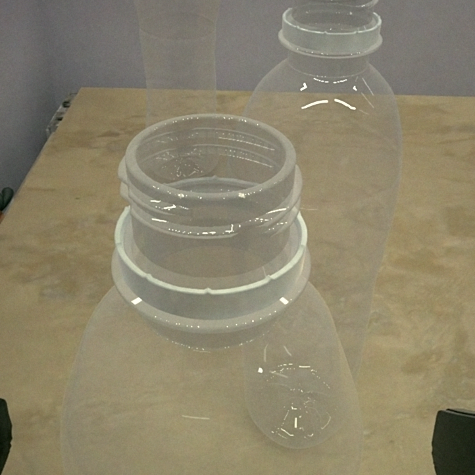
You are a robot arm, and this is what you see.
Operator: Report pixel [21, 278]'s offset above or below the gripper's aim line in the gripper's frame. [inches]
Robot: 4.9 inches down
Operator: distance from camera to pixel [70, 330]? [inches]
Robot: roughly 13.2 inches
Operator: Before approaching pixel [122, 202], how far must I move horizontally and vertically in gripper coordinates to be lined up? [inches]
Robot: 3.5 inches left, 4.6 inches down
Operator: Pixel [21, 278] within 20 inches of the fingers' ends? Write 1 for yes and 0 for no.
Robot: 1
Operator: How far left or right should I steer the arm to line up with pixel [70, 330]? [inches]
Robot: 3.8 inches left
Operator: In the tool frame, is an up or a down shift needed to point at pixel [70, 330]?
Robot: down
